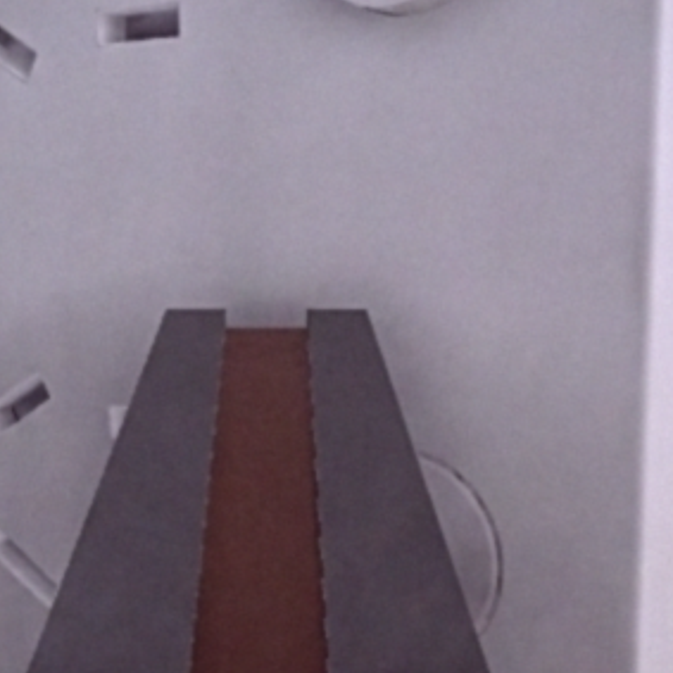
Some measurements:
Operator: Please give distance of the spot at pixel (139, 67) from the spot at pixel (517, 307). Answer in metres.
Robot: Around 0.034 meters
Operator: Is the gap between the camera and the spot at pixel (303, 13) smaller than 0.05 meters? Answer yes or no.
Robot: No
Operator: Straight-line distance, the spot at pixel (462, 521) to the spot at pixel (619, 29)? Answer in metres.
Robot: Around 0.031 meters
